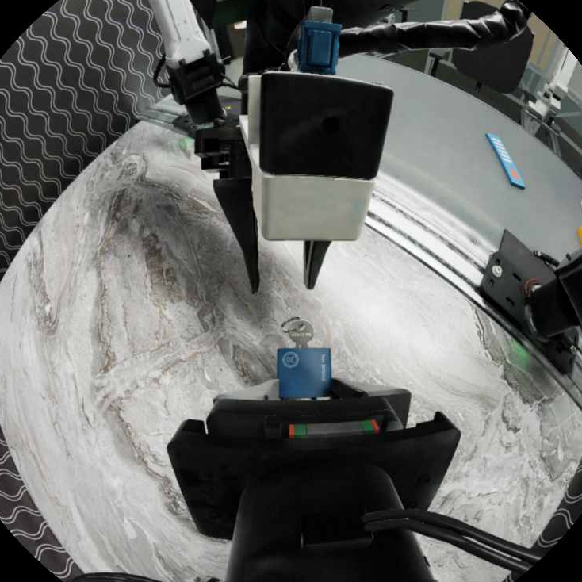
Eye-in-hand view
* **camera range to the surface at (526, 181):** 299 mm
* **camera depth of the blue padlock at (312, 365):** 165 mm
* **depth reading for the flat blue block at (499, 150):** 317 mm
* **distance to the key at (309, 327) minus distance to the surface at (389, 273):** -82 mm
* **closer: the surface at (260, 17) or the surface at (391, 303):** The surface at (260, 17)
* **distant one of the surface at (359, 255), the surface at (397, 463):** The surface at (359, 255)
